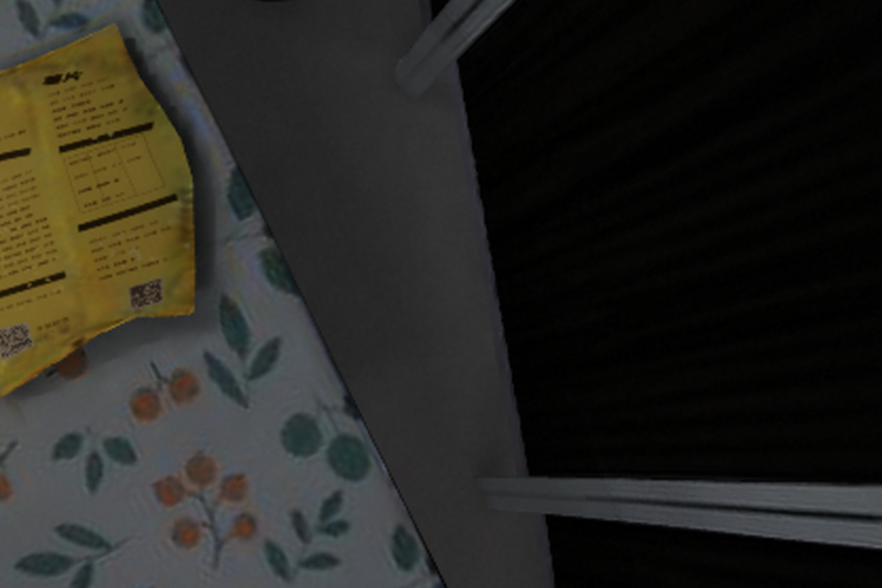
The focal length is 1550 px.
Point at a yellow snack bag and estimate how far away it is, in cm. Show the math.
Location: (22, 197)
Endpoints: (29, 61), (106, 329)
Span in pixels = √((106 - 29)² + (329 - 61)²) = 279 px
Physical span ≈ 20.4 cm
Depth = focal length × physical span / span in pixels = 1550 × 20.4 / 279 = 113.3 cm
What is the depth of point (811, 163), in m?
1.01
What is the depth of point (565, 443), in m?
1.58
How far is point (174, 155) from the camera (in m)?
1.12
